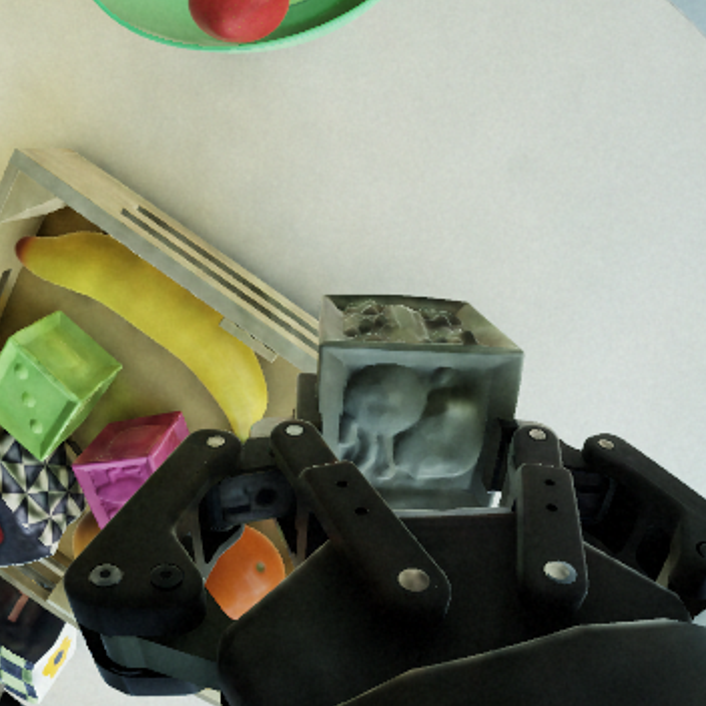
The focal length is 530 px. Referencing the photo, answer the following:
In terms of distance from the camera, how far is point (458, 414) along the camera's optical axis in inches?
5.63

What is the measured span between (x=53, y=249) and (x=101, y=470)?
0.404 feet

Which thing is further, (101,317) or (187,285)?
(101,317)

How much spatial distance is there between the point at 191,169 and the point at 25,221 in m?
0.099

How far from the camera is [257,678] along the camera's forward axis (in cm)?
6.2

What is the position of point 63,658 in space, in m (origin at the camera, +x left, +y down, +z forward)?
(0.249, 0.271, 0.357)

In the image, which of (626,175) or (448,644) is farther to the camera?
(626,175)

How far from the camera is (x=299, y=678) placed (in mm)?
63

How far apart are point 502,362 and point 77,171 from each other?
0.225 m

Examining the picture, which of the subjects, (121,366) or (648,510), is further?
(121,366)

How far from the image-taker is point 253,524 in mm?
329

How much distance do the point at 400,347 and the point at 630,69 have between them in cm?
23.7

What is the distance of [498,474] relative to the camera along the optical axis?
143 millimetres

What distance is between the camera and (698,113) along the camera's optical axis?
0.242 m

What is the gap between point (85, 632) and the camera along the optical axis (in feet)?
0.246

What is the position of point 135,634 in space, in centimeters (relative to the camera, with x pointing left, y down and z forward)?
(3.5, 4.6, 7.2)

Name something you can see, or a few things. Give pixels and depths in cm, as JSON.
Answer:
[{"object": "green cube", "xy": [39, 366], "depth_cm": 23.7}]

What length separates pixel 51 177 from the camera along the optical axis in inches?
8.26
